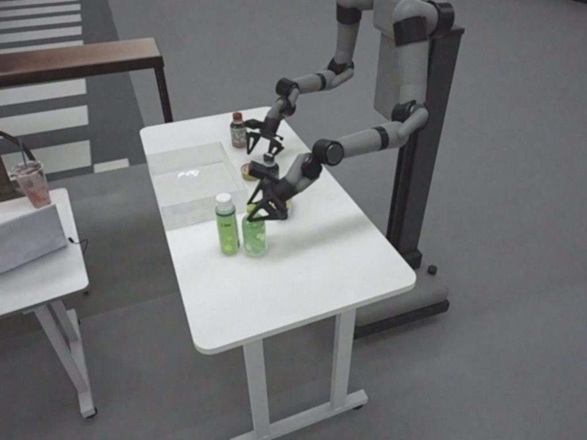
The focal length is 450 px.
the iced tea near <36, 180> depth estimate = 5.1 ft
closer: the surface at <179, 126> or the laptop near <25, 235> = the laptop near <25, 235>
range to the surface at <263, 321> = 3.5 ft
